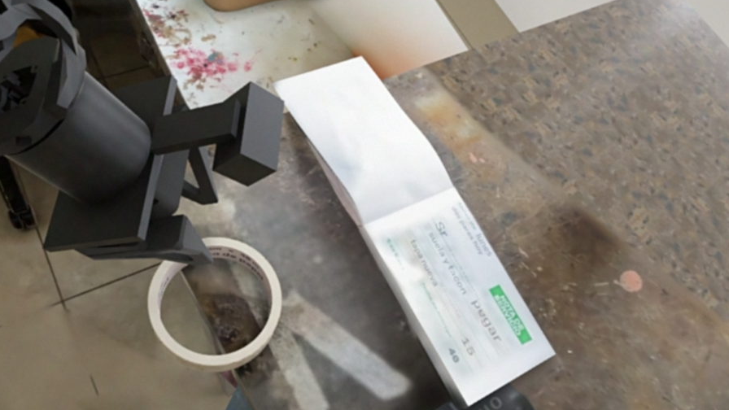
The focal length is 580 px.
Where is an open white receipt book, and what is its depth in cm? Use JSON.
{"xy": [371, 145], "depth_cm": 51.3}
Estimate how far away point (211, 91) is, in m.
0.95
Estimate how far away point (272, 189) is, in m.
0.49
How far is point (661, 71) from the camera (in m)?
0.64
